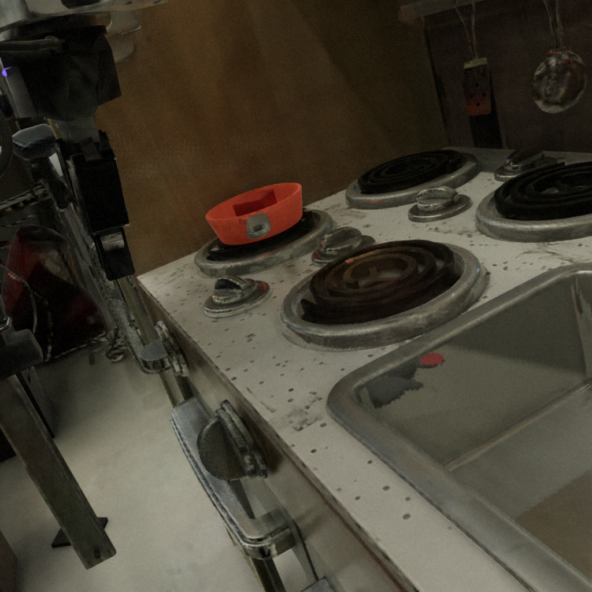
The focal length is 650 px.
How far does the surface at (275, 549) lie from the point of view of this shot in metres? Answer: About 0.443 metres
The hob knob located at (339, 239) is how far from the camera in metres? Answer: About 0.513 metres
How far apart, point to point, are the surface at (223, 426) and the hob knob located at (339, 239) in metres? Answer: About 0.183 metres
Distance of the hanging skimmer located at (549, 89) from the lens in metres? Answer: About 0.505 metres
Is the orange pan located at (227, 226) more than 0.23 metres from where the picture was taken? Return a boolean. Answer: True
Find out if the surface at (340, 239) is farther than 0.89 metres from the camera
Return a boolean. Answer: False
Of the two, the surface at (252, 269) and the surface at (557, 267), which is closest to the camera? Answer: The surface at (557, 267)
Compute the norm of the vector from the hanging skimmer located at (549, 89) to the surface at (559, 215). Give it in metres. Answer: About 0.133 metres
